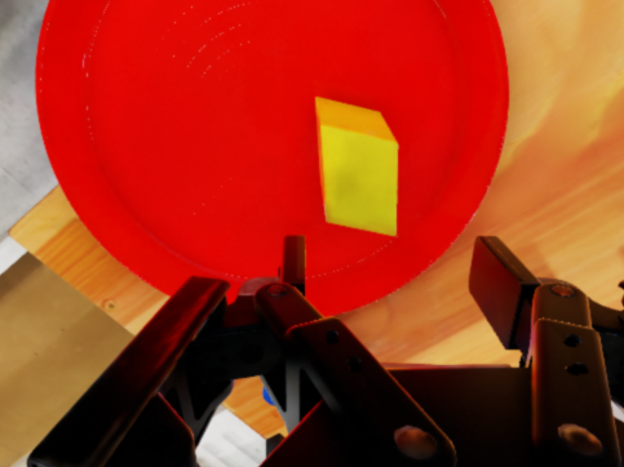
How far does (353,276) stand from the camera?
242 millimetres

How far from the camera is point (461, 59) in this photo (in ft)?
0.64

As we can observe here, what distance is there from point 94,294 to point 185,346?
0.18 m

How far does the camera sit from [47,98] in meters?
0.18

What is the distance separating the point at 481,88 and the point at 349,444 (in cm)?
15.8

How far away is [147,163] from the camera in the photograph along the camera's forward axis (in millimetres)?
215

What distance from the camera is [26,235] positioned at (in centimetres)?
23.5

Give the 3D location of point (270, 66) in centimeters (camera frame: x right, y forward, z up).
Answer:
(-1.7, 19.5, 6.7)

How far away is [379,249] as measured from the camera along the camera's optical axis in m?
0.24

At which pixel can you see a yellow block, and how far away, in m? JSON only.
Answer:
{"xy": [352, 168], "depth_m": 0.176}

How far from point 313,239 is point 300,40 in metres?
0.09

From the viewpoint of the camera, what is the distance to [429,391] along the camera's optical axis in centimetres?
9.2

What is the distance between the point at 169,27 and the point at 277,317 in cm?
13.4

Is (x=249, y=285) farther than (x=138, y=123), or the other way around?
(x=138, y=123)

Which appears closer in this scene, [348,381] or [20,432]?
[348,381]

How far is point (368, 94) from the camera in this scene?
202 mm

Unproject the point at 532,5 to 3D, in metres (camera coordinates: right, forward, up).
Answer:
(0.085, 0.191, 0.088)

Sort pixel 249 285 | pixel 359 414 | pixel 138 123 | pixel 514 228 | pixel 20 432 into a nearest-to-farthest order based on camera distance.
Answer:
pixel 359 414 < pixel 249 285 < pixel 138 123 < pixel 514 228 < pixel 20 432
